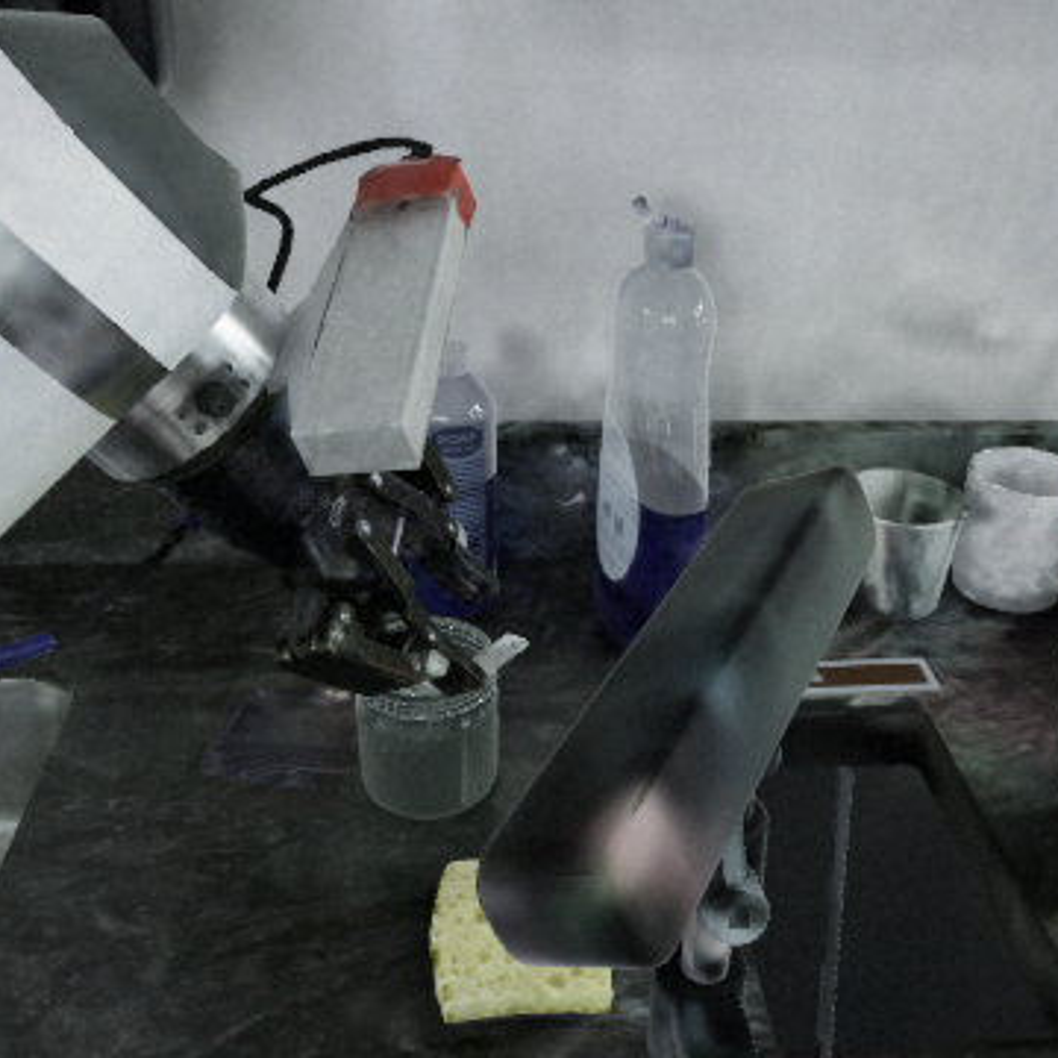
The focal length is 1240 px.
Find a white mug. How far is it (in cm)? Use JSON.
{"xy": [1033, 504], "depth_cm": 80.5}
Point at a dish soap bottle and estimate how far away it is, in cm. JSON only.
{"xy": [627, 595], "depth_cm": 77.1}
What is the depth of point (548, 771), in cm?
26.1
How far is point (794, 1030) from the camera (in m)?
1.060
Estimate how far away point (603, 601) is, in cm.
80.5
